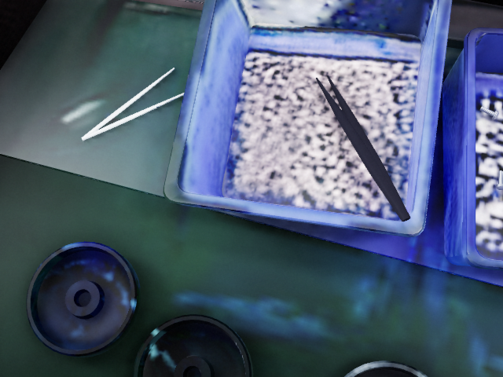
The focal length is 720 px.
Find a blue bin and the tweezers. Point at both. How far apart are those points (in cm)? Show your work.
Blue bin: at (202, 154), depth: about 39.1 cm
Tweezers: at (386, 184), depth: about 35.9 cm
Offset in the image plane: about 9.5 cm
Depth offset = 39.1 - 35.9 = 3.2 cm
Distance = sqrt(offset in the image plane^2 + depth offset^2) = sqrt(9.5^2 + 3.2^2) = 10.0 cm
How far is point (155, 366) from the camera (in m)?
0.393
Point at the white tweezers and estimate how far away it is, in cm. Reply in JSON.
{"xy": [93, 130], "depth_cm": 44.9}
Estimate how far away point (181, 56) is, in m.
0.459
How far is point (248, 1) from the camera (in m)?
0.429
